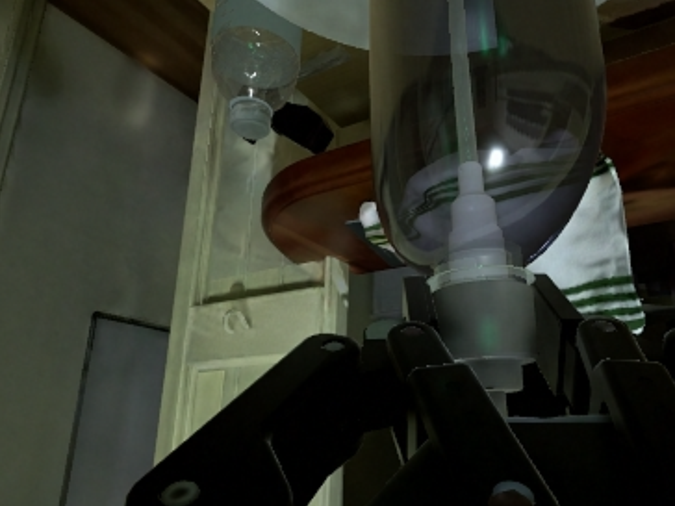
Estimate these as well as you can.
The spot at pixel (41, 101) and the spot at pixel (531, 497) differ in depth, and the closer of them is the spot at pixel (531, 497).
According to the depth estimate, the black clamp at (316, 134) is 0.6m from the camera.
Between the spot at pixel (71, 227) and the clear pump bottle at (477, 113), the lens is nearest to the clear pump bottle at (477, 113).
